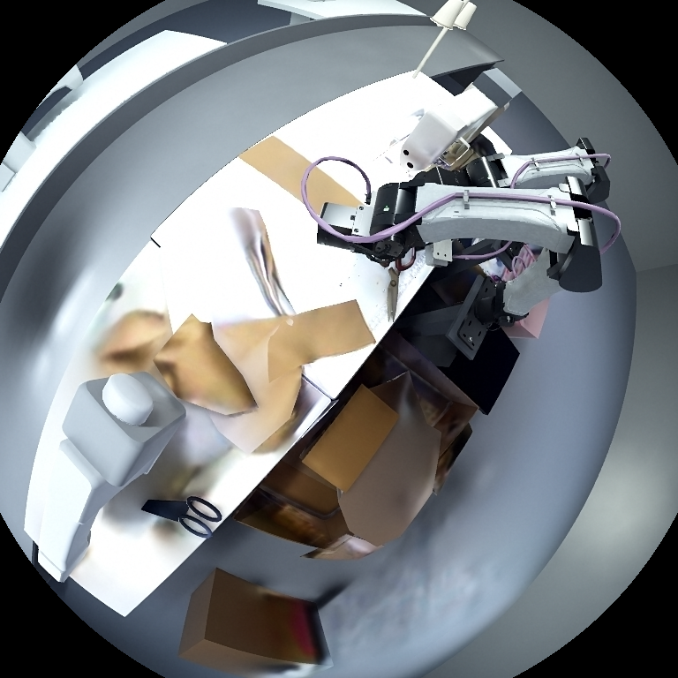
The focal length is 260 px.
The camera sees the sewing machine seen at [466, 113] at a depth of 36.3 centimeters.
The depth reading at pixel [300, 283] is 51.6 centimeters.
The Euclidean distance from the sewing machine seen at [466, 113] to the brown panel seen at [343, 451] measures 90.6 centimeters.
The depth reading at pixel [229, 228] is 47.4 centimeters.
